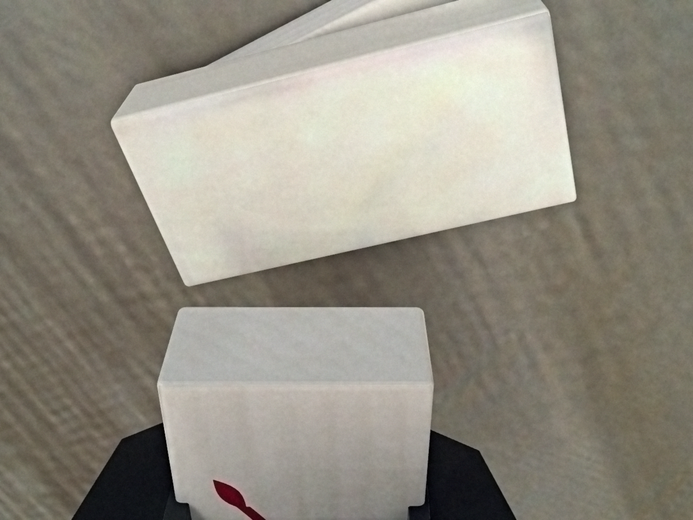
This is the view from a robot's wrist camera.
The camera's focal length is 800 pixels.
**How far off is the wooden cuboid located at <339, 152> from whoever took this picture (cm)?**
11.1 centimeters.

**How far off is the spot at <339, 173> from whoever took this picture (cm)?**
11.2 centimeters.

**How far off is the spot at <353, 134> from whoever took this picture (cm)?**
10.9 centimeters.

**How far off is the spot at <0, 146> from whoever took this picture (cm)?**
14.5 centimeters.

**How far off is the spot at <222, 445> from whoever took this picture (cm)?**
8.7 centimeters.

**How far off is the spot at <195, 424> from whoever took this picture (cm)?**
8.5 centimeters.

